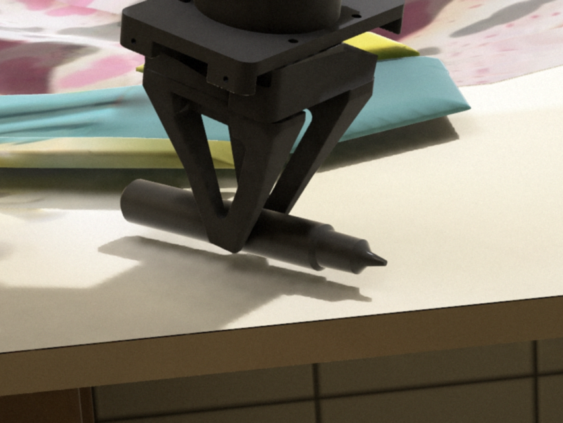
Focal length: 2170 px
Prompt: Based on this photo, what's the distance between the surface at 461,359 and the black marker pen at 275,233, in centimetres?
Response: 164.9

Prompt: Which is the far one, the black marker pen at 275,233 or the surface at 461,359?
Response: surface at 461,359

Prompt: Camera-to-surface at 286,225 range, in centimetres?
Response: 85.9

Prompt: From the camera's point of view, is the surface at 232,147 more than 190cm away?
Response: no

